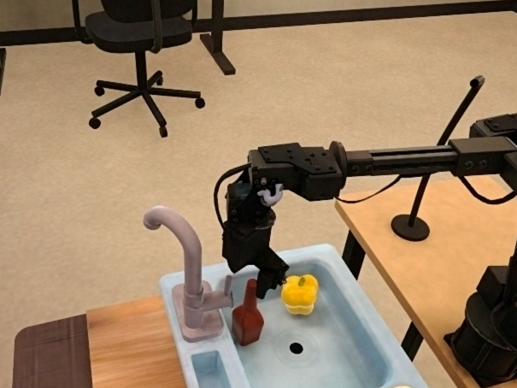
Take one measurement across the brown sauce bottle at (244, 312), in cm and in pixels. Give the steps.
Real span ≈ 4.0 cm
Opposite edges: (231, 312), (260, 312)
Apparent span = 260 - 231 = 29 px
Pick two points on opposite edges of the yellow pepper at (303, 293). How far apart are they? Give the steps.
Real span ≈ 4.7 cm
Opposite edges: (281, 292), (316, 295)
Apparent span = √((316 - 281)² + (295 - 292)²) = 35 px
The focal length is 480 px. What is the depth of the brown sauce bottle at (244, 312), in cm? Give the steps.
Depth = focal length · real span / apparent span = 480 · 4.0 / 29 = 66.2 cm
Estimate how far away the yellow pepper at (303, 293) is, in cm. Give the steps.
Depth = focal length · real span / apparent span = 480 · 4.7 / 35 = 64.5 cm
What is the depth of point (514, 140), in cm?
50.4
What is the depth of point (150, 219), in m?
0.55
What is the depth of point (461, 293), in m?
0.81
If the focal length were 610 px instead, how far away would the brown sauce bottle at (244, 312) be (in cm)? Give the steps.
Depth = focal length · real span / apparent span = 610 · 4.0 / 29 = 84.1 cm
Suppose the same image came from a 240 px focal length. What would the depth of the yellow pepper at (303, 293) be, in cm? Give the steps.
Depth = focal length · real span / apparent span = 240 · 4.7 / 35 = 32.2 cm
